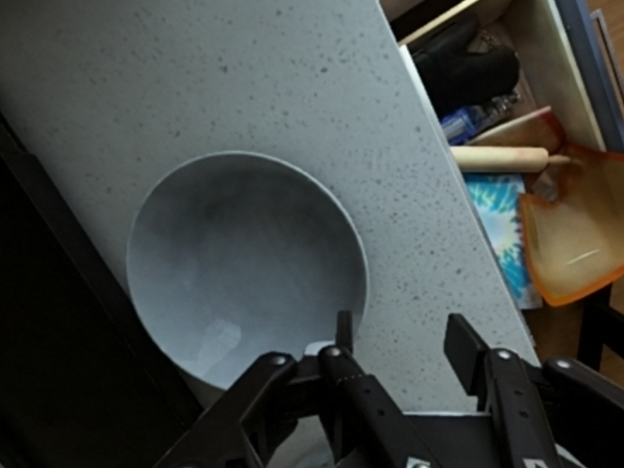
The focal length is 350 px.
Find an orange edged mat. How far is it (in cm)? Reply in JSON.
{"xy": [593, 213], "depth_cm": 88.1}
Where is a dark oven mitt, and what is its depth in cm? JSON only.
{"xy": [490, 74], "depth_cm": 78.1}
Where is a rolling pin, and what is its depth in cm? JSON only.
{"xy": [537, 164], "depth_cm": 84.6}
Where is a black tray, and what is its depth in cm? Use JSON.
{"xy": [33, 331], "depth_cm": 33.4}
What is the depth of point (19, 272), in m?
0.318
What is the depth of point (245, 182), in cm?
28.6
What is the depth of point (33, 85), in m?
0.291
